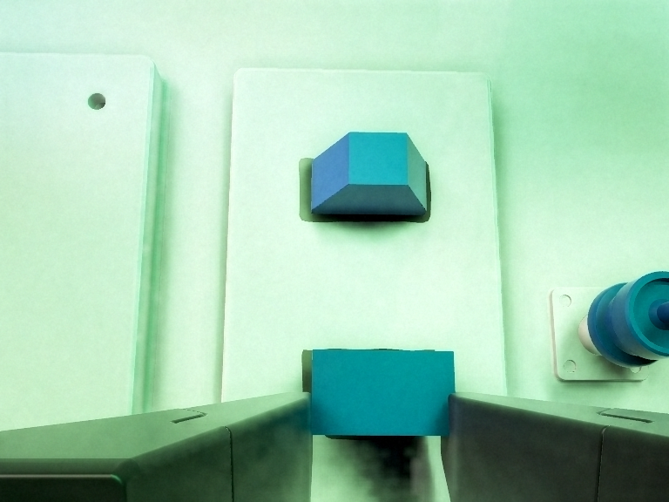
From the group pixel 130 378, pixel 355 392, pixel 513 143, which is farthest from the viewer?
pixel 513 143

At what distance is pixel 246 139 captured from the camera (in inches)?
5.30

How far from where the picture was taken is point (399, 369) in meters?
0.10

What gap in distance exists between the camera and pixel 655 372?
0.446 feet

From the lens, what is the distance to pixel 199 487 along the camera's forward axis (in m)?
0.05

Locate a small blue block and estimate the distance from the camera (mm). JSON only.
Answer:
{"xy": [381, 172], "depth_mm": 117}

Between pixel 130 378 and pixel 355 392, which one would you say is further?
pixel 130 378

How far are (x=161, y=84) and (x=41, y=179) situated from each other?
30mm

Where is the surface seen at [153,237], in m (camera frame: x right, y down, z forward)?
(-0.035, -0.003, 0.137)

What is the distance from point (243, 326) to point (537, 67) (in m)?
0.08

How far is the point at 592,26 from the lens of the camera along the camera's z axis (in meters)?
0.15

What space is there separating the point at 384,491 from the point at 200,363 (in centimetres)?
4.1

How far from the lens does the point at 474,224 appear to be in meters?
0.13

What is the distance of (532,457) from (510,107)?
93mm

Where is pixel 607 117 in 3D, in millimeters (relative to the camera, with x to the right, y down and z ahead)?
(57, -28, 148)

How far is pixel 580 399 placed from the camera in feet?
0.44

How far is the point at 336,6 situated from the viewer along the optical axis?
15.1 cm

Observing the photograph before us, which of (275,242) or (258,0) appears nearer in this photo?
(275,242)
